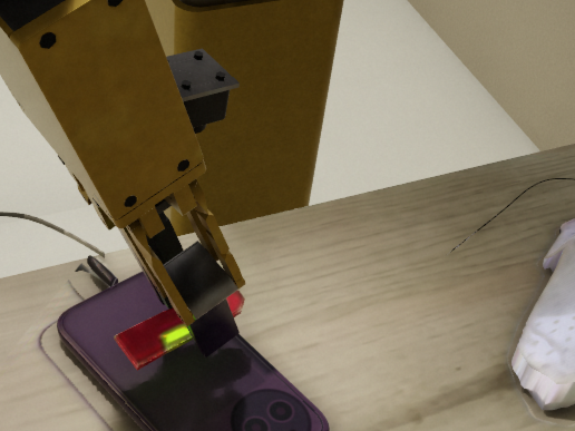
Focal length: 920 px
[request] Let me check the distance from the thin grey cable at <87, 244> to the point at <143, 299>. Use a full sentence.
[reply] The Euclidean distance from the thin grey cable at <87, 244> to the point at <143, 299> measures 0.055 m.
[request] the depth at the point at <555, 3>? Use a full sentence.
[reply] The camera is separated from the point at <555, 3> by 1.771 m.
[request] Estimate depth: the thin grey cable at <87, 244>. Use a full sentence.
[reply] As far as I can tell, the thin grey cable at <87, 244> is 0.547 m from the camera.
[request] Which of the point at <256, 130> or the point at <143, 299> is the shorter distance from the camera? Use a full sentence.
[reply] In the depth comparison of the point at <256, 130> and the point at <143, 299>, the closer one is the point at <143, 299>.
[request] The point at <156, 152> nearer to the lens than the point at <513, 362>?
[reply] Yes
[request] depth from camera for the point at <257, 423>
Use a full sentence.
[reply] Looking through the camera, the point at <257, 423> is about 0.467 m away.
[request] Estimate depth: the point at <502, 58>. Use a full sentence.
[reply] The camera sees the point at <502, 58> at a depth of 1.959 m.
